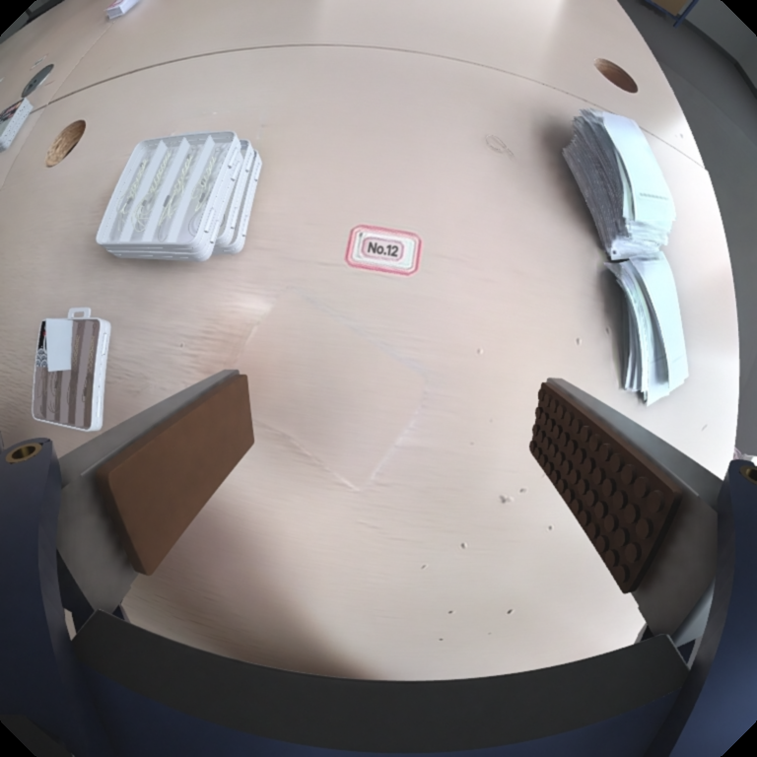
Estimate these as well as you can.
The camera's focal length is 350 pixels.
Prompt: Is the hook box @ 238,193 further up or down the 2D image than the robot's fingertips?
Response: In the 2D image, the hook box @ 238,193 appears further up.

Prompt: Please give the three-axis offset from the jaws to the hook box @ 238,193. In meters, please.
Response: For the jaws to reach the hook box @ 238,193, they need to travel 0.081 m to the left, 0.083 m up and 0.076 m forward.

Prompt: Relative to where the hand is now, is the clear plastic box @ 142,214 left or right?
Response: The lateral correction needed for the clear plastic box @ 142,214 is to the left.

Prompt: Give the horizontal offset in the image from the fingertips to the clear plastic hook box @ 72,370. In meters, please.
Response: The side-to-side move that centers the gripper on the clear plastic hook box @ 72,370 is 0.187 m to the left.

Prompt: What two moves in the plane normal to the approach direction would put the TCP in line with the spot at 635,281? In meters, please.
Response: In the wrist camera view, aligning the jaws with the spot at 635,281 takes a move of 0.143 m to the right and 0.044 m up.

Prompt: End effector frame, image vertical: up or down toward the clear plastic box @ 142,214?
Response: To line up on the clear plastic box @ 142,214, the camera view shows the gripper should go up.

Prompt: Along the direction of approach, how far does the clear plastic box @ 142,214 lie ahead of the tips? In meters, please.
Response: The remaining forward travel before the fingers are even with the clear plastic box @ 142,214 is 0.045 m.

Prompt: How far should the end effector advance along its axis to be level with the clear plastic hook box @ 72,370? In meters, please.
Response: Along the gripper's pointing direction, the clear plastic hook box @ 72,370 lies ahead of the fingertips by 0.044 m.

